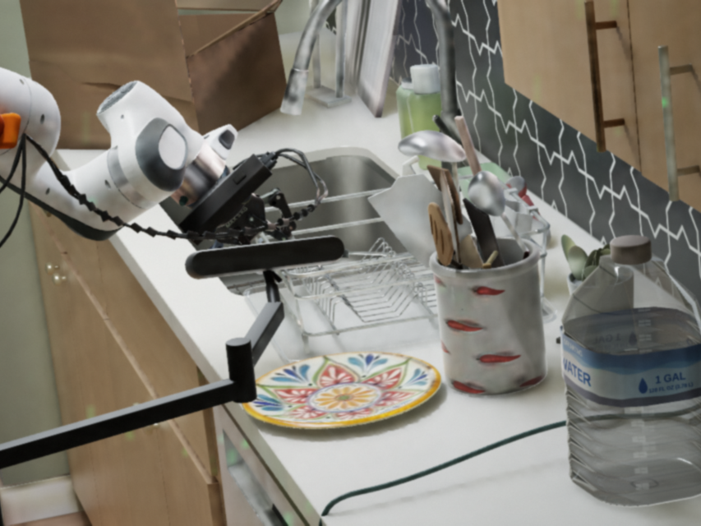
(1) In three-dimensional space, how far apart are the white utensil crock near 494,325 and the large water bottle near 638,364 in cm?
Solution: approx. 43 cm
(2) Looking at this photo, what's the depth of the white utensil crock near 494,325 in cm?
Solution: approx. 333 cm
(3) Between the large water bottle near 638,364 and the spot at 121,186, what's closest to the camera?
Solution: the large water bottle near 638,364
(4) Need depth of the spot at 152,216 from the camera. Answer in cm.
Solution: approx. 431 cm
(5) Give the depth of the floral plate near 338,404 relative to the camera. Answer in cm.
Solution: approx. 339 cm
